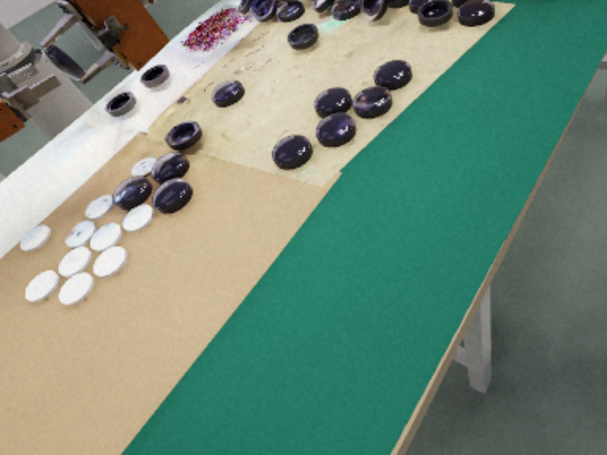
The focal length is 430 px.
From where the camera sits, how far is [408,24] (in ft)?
2.54

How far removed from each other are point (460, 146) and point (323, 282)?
0.26 metres

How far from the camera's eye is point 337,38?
82.7 cm

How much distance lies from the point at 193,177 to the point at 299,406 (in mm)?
422

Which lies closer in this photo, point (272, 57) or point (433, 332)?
point (433, 332)

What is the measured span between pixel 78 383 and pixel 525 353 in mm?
1010

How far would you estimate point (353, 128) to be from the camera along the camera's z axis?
25.06 inches

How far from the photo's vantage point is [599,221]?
3.911 feet

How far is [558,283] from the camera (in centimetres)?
113.5

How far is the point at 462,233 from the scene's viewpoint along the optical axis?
0.48 metres

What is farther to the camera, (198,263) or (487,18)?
(487,18)

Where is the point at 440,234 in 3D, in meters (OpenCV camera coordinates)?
(0.165, 0.009, 0.493)

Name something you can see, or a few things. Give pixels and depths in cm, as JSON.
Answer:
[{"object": "black button", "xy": [323, 101], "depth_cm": 68.7}, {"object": "dark button", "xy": [372, 10], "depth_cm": 82.5}]

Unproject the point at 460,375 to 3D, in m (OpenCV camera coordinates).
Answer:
(0.425, 0.395, 1.095)

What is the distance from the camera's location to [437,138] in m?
0.59

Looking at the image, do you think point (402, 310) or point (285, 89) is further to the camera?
point (285, 89)

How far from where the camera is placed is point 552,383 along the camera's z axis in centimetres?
100.2

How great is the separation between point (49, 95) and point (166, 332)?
3.407 ft
